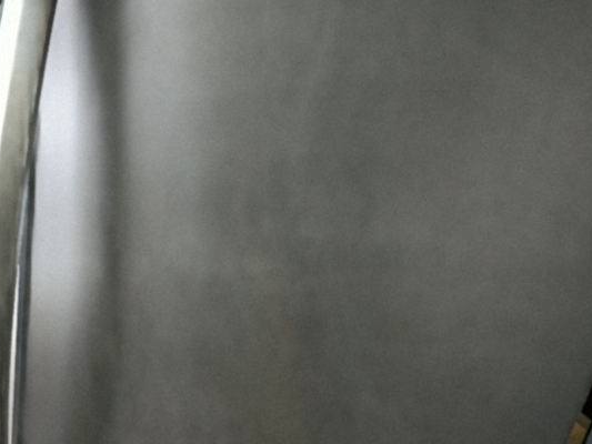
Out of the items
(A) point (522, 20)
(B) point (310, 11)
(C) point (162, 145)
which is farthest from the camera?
(C) point (162, 145)

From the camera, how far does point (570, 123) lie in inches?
18.84

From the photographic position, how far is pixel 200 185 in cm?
57.5

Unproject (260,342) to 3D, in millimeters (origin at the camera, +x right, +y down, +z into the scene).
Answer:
(-26, 90, 607)

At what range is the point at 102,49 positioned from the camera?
1.854ft

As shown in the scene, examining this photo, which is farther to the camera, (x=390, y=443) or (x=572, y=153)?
(x=390, y=443)

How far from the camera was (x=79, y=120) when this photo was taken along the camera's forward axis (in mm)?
594

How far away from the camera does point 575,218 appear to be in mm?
499

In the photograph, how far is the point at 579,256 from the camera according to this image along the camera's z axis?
50.7cm

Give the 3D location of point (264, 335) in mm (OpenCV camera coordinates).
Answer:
(-23, 84, 603)

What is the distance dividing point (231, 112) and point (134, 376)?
247mm

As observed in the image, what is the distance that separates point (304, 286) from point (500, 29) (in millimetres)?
220

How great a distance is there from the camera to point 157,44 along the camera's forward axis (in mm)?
548

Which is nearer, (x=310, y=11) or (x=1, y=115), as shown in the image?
(x=310, y=11)

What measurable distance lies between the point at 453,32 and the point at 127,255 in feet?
0.973

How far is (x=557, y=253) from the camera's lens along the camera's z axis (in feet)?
1.675

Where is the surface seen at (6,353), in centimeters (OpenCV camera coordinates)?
(-21.8, 9.9, 61.5)

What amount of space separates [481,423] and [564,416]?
57 millimetres

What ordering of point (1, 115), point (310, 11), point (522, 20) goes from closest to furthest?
point (522, 20)
point (310, 11)
point (1, 115)

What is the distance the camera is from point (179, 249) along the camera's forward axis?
0.601 m

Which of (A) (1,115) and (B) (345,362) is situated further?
(B) (345,362)

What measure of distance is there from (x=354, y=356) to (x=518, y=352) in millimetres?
114

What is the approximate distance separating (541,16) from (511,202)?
11.4 cm
